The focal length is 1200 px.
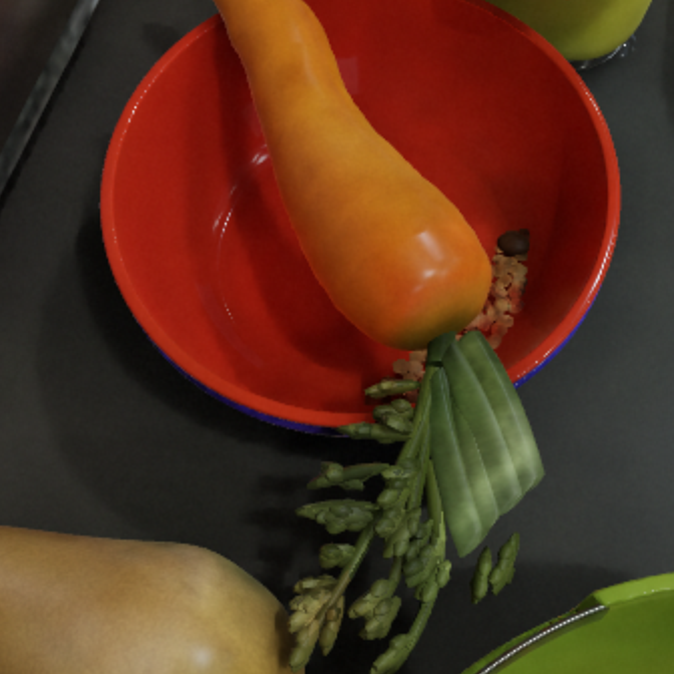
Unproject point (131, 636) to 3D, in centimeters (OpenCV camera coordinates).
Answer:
(-4.5, 6.6, 26.6)

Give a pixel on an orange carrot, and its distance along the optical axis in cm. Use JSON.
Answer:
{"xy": [430, 249], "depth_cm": 28.7}

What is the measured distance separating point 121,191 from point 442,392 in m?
0.11

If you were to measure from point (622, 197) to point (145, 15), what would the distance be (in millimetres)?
174

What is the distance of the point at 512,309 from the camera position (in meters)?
0.35

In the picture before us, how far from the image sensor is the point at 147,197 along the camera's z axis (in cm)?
34.9

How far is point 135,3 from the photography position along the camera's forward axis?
421 mm

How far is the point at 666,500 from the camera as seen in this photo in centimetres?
33.9

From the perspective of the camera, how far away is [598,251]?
313 mm

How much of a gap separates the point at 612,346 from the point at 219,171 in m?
0.13

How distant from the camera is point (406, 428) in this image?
0.28m

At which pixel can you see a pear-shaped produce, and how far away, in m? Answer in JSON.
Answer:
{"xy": [49, 638], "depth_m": 0.273}

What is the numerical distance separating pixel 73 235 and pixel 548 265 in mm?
149

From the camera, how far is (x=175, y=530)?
1.125 ft

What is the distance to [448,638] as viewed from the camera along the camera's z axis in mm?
327

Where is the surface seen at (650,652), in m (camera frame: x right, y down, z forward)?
(0.073, 0.074, 0.276)
